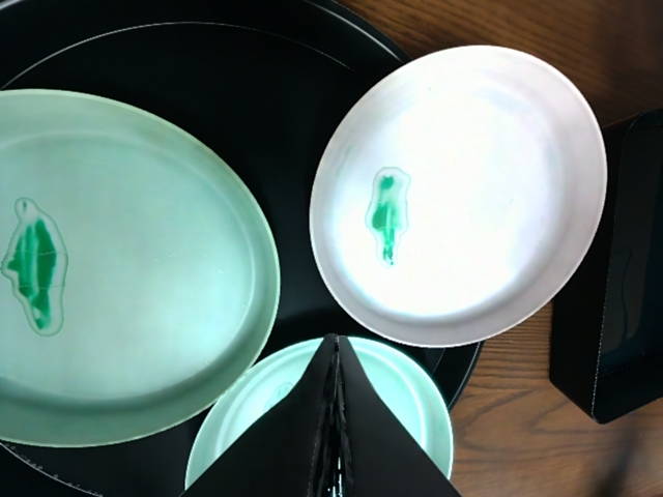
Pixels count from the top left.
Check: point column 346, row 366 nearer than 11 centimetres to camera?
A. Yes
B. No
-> A.
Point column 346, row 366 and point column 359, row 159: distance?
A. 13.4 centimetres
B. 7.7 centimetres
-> A.
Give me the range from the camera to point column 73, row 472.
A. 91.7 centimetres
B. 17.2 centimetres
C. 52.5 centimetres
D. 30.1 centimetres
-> B.
